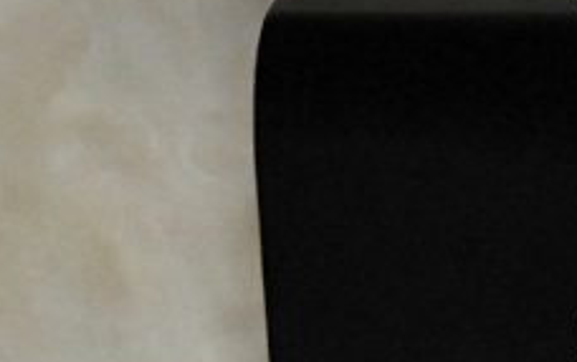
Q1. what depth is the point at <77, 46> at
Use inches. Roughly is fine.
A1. Somewhere near 9in.

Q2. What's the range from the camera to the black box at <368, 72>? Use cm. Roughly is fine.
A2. Close to 12cm.

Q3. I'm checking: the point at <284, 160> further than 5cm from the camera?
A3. Yes

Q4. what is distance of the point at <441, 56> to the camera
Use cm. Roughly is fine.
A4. 12cm.

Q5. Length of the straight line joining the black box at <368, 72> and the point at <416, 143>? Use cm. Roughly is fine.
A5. About 1cm, straight-line.

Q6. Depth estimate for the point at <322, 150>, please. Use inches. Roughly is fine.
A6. Around 5in.

